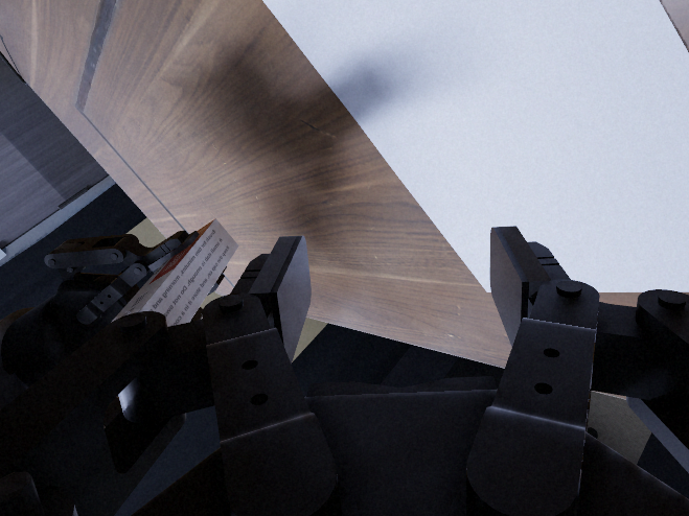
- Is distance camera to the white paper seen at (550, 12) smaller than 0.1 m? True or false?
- False.
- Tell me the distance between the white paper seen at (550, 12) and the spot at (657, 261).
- About 0.14 m.
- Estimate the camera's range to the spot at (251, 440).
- About 0.07 m.
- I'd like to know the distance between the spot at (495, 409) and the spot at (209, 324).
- About 0.06 m.
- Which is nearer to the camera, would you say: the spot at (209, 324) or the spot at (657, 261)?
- The spot at (209, 324).
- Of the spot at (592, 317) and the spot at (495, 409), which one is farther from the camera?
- The spot at (592, 317).
